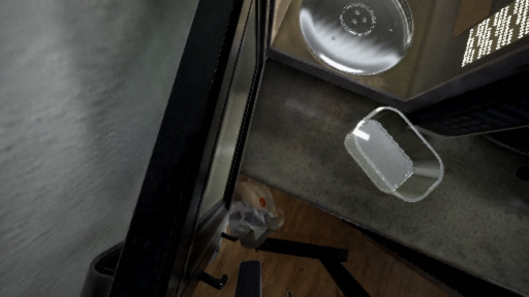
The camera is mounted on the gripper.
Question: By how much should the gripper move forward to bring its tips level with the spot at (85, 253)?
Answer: That'd be 9.3 centimetres.

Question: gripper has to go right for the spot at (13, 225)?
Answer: no

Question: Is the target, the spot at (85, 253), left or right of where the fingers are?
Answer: Left!

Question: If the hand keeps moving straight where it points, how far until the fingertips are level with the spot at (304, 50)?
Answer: Approx. 32.6 centimetres.

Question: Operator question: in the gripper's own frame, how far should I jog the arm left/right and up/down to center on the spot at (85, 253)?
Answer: You'd move 20.5 centimetres left and 8.0 centimetres down.

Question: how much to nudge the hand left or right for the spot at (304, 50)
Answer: I'd say 9.4 centimetres right.

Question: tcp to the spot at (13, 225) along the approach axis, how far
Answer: 3.6 centimetres along the approach axis.

